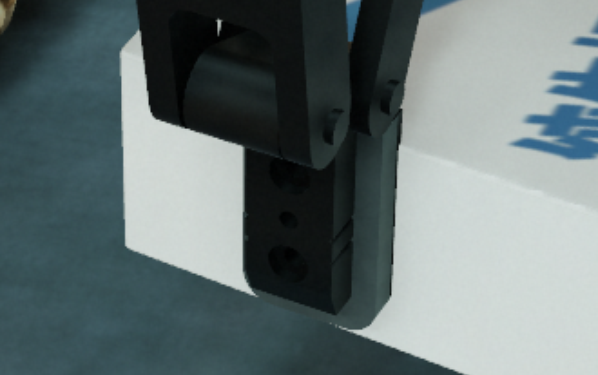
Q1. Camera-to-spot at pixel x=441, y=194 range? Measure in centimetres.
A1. 37.3 centimeters

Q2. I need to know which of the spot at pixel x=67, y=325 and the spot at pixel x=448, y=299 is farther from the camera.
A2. the spot at pixel x=67, y=325

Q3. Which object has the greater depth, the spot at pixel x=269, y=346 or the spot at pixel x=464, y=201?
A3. the spot at pixel x=269, y=346

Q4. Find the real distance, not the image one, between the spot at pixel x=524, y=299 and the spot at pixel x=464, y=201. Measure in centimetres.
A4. 1.7 centimeters

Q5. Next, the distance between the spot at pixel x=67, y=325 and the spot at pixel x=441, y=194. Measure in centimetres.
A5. 11.7 centimeters

